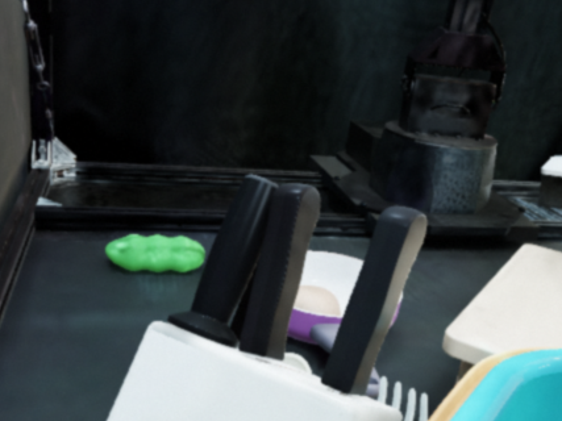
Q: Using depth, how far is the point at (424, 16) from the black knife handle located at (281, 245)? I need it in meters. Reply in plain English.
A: The Euclidean distance from the point at (424, 16) to the black knife handle located at (281, 245) measures 0.751 meters.
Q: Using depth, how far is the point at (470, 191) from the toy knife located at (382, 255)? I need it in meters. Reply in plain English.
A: The Euclidean distance from the point at (470, 191) to the toy knife located at (382, 255) measures 0.530 meters.
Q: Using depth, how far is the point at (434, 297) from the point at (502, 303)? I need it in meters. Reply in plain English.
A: The Euclidean distance from the point at (434, 297) to the point at (502, 303) measures 0.266 meters.
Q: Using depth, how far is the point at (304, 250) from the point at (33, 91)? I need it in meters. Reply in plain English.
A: The Euclidean distance from the point at (304, 250) to the point at (33, 91) measures 0.607 meters.
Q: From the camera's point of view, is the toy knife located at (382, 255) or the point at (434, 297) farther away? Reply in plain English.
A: Of the point at (434, 297) and the toy knife located at (382, 255), the more remote from the camera is the point at (434, 297).
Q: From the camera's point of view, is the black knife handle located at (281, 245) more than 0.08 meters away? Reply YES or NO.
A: YES
